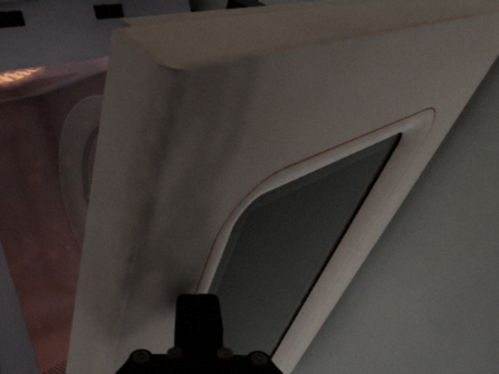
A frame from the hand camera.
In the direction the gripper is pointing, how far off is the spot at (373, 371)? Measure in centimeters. 14.9cm
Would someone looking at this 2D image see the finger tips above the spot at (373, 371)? yes
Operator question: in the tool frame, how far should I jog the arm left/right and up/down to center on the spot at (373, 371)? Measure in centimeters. right 15.3cm / down 20.1cm
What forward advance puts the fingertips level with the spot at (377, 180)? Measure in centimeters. 10.6cm
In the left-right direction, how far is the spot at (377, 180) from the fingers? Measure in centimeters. right 10.6cm
